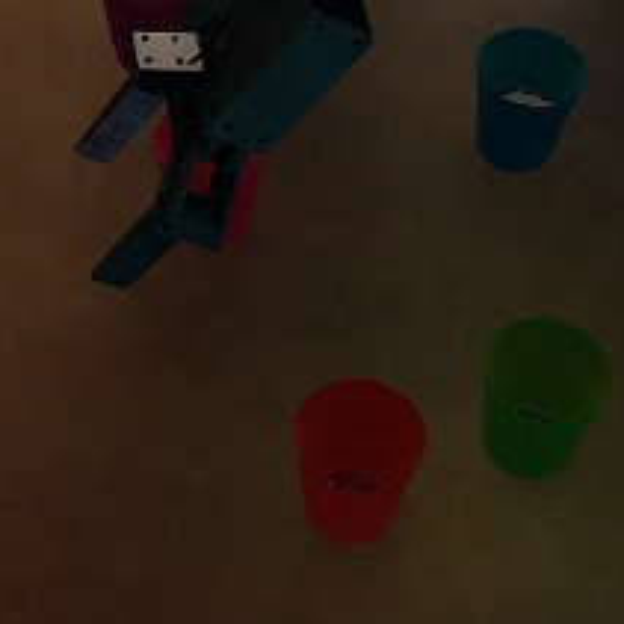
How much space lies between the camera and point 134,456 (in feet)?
3.386

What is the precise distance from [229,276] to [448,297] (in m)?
0.149

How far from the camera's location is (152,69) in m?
0.828

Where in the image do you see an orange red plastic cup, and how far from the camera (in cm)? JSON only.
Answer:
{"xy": [350, 450], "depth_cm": 102.2}

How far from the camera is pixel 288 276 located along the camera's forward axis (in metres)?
1.122

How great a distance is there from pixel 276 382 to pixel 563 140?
303 millimetres

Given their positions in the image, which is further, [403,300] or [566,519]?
[403,300]

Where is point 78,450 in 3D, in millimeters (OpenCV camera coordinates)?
(-146, 86, 1032)

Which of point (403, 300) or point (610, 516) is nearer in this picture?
point (610, 516)

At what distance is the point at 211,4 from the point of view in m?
0.851

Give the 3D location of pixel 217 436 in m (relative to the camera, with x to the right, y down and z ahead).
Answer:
(-0.060, 0.078, 1.044)

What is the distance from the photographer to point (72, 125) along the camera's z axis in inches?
46.90

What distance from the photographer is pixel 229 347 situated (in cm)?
108.4

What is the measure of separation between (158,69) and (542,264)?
402 millimetres

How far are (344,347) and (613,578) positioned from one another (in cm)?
22.5

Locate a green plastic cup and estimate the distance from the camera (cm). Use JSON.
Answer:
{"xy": [551, 418], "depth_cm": 106.3}

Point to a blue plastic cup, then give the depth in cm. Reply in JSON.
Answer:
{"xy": [539, 99], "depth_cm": 119.2}

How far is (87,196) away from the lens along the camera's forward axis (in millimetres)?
1153

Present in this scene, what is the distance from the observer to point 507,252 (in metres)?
1.144
